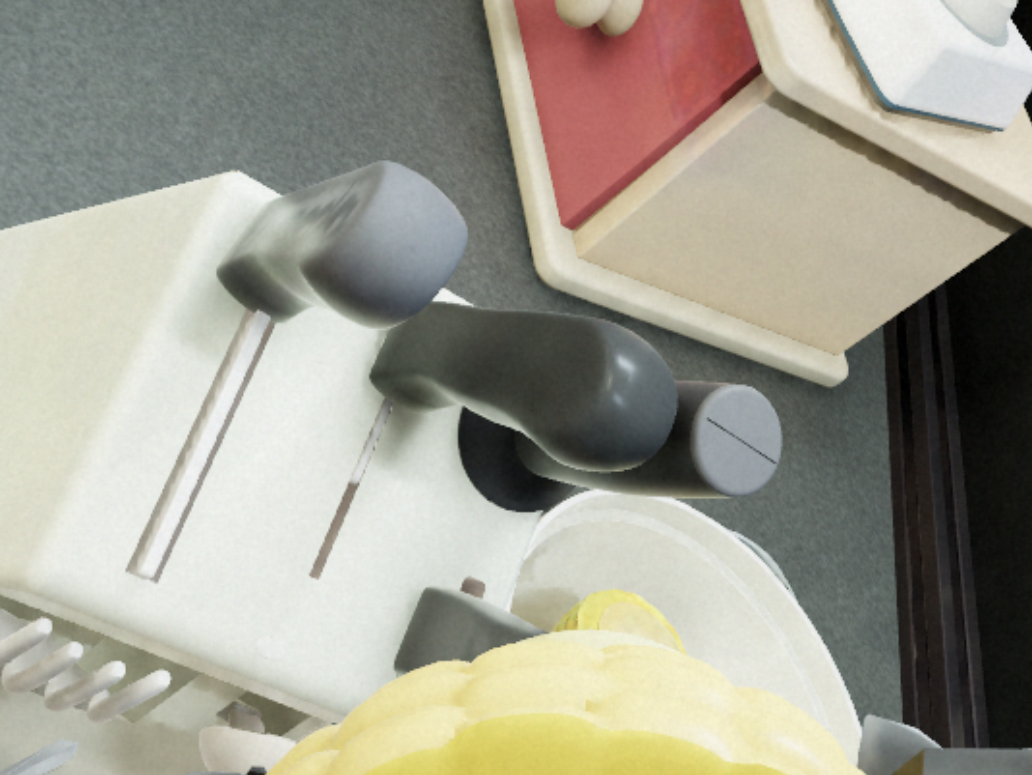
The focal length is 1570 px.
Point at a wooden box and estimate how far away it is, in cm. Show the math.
Position in the image: (758, 113)
Opposite edges: (535, 267), (830, 20)
Size in the image = sqrt((830 - 535)^2 + (267 - 20)^2) = 385 px
Actual size: about 11.8 cm
Distance = focal length * actual size / size in the image = 1570 * 11.8 / 385 = 48.1 cm
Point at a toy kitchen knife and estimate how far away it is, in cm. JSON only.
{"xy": [603, 402], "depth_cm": 18.9}
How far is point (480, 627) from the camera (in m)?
0.216
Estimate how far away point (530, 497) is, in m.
0.242
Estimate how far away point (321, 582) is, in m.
0.226
